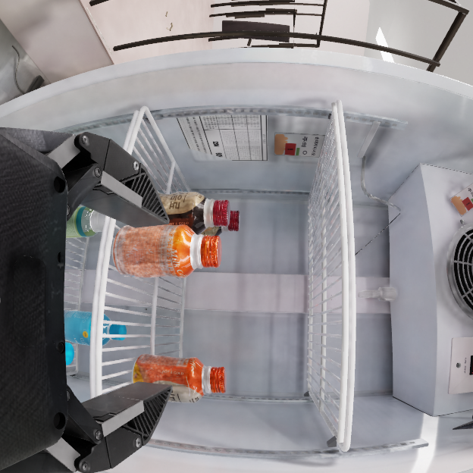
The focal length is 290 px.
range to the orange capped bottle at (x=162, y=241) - 308 mm
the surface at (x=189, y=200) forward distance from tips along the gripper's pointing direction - 163 mm
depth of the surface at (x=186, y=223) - 374 mm
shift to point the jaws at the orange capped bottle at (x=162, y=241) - 59 mm to the left and 69 mm up
